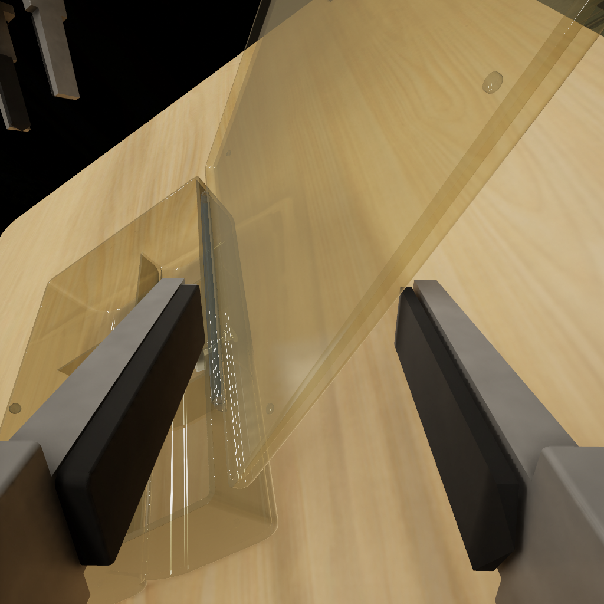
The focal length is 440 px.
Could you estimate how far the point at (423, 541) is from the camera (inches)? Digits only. 5.0
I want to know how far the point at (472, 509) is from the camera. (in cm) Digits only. 4.4
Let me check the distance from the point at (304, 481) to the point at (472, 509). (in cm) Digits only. 12.3
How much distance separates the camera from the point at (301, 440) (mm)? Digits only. 168
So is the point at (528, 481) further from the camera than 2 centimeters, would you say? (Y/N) Y.
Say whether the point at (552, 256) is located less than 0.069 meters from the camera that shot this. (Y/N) N.
